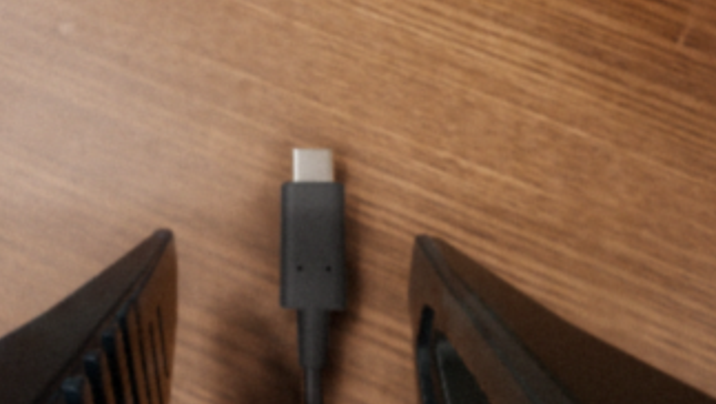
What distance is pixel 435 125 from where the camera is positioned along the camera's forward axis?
0.120 metres

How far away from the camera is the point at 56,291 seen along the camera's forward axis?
4.11 inches

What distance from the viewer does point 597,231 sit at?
0.121m

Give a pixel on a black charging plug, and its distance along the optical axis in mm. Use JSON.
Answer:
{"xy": [304, 247], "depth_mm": 105}

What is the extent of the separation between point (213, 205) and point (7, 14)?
60 mm

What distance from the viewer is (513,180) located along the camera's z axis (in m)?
0.120

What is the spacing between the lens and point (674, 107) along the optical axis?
128mm

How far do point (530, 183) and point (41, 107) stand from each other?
0.323 ft

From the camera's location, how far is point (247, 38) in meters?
0.117

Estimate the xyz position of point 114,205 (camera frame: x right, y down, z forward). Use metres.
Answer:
(-0.047, 0.000, 0.108)

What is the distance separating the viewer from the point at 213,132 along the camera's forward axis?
4.46 inches

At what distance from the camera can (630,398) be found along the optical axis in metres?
0.050

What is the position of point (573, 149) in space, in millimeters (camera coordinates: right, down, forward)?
(41, -12, 123)

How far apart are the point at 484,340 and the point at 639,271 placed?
0.234 ft
